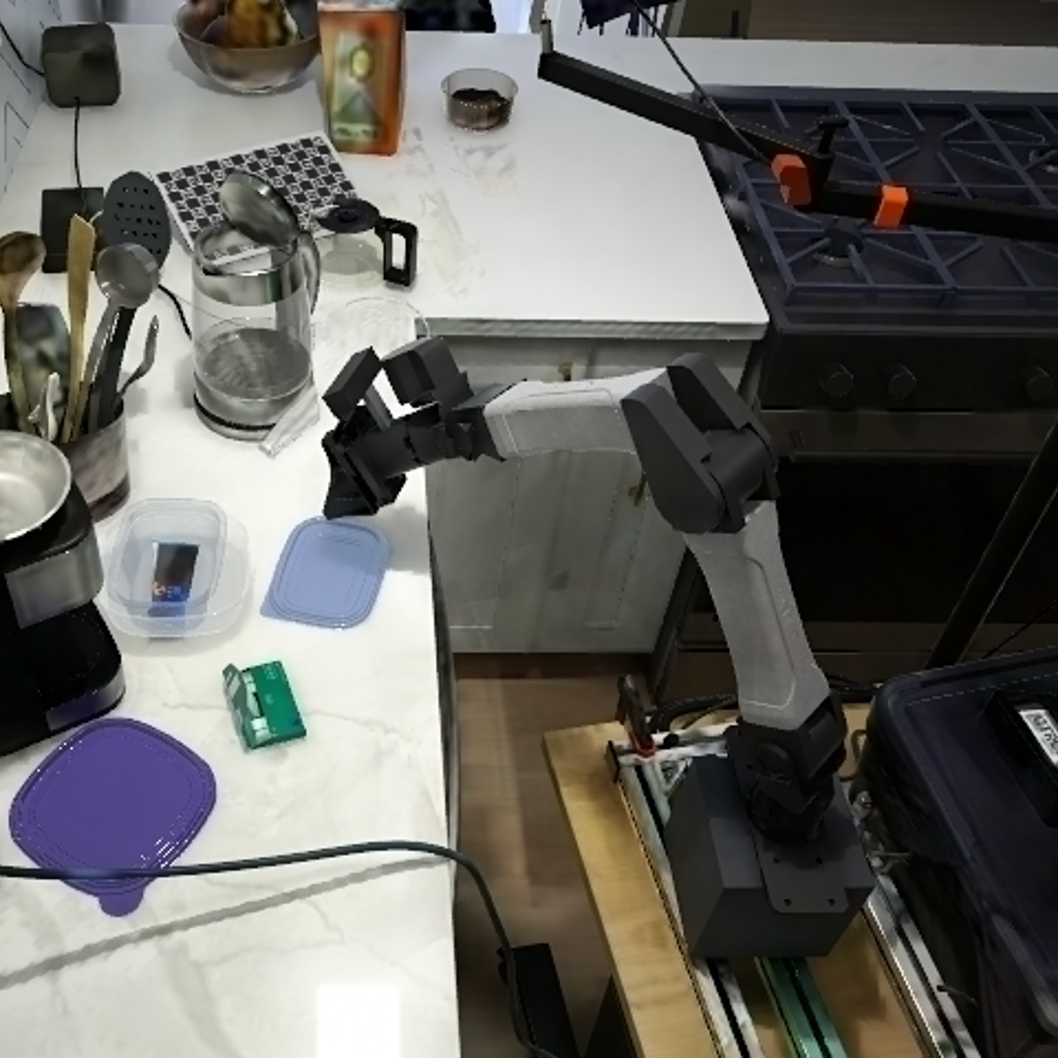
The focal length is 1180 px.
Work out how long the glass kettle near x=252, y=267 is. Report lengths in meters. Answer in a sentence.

It's 0.3 m long.

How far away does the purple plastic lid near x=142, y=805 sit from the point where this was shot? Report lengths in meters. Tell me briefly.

Roughly 1.1 m from the viewpoint.

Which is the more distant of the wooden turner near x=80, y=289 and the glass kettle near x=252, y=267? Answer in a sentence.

The glass kettle is farther.

